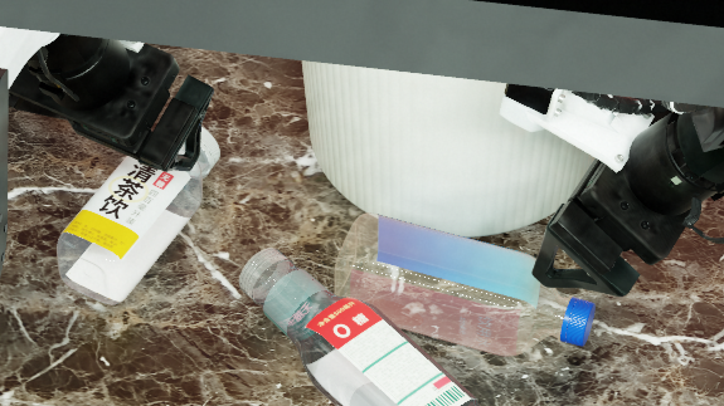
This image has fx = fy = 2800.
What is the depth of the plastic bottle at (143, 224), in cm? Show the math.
True size ≈ 6.5 cm
Endpoints: (99, 188), (169, 245)
Size in pixels = √((169 - 99)² + (245 - 188)²) = 90 px
Depth = focal length · true size / size in pixels = 2800 · 6.5 / 90 = 202.2 cm
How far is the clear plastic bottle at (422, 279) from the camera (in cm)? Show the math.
True size ≈ 16.1 cm
Endpoints: (337, 256), (563, 318)
Size in pixels = √((563 - 337)² + (318 - 256)²) = 234 px
Depth = focal length · true size / size in pixels = 2800 · 16.1 / 234 = 192.6 cm
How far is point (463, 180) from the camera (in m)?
1.95
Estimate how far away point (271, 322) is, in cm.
195.7
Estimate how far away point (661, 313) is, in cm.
196.5
